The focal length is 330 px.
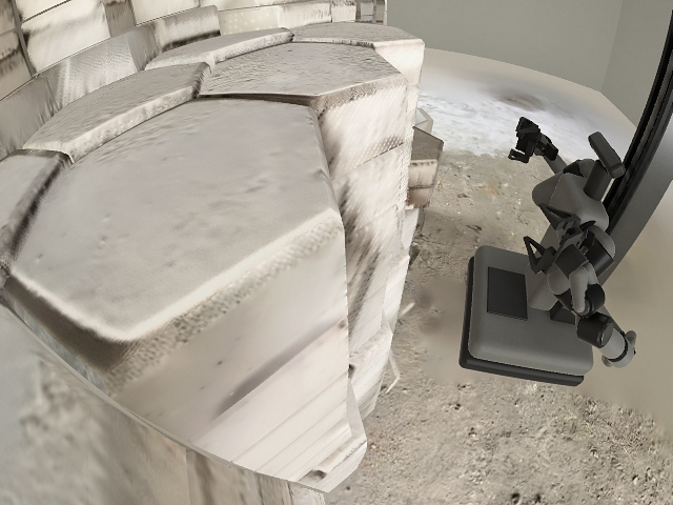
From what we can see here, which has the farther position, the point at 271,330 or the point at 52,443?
the point at 271,330

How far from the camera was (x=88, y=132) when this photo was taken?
18.9cm

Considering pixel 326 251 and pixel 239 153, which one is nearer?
pixel 326 251

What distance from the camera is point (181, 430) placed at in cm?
12.7

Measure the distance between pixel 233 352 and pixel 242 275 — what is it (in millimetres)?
37

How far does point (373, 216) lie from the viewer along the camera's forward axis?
0.343 m

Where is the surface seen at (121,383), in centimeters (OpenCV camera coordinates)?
(-7.4, 4.5, 8.9)

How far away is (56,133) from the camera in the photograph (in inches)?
7.92

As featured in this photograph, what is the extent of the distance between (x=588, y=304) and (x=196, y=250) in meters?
0.621

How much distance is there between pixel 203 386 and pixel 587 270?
2.075 feet

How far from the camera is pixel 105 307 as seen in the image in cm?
10.4

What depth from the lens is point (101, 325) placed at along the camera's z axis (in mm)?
99

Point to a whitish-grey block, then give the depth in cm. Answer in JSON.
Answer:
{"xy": [357, 290], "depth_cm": 41.3}

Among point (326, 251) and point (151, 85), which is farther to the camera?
point (151, 85)

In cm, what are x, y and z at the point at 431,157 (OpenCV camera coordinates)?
(22.4, -22.4, 72.4)

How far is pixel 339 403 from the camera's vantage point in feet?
0.941

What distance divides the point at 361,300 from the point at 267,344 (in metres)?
0.306

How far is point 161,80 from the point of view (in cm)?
25.6
